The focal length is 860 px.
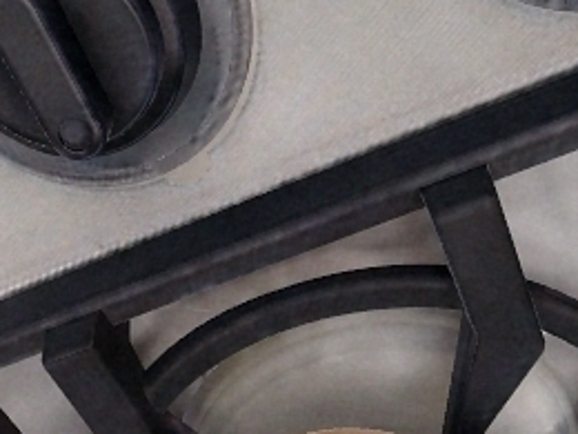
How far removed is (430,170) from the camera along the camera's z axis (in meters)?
0.129

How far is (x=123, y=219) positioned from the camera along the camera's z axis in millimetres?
144

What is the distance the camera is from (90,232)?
145 mm

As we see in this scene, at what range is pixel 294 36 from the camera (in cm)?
13.0

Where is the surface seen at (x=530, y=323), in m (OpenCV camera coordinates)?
(0.037, 0.016, 0.132)

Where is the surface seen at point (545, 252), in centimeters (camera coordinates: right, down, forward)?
(4.4, 0.6, 14.8)

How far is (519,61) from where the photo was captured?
0.433ft

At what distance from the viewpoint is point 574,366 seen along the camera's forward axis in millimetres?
160

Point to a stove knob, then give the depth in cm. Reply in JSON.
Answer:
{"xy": [36, 25], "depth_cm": 10.5}

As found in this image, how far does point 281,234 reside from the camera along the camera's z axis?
134 millimetres

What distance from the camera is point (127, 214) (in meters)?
0.143

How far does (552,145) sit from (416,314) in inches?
1.54
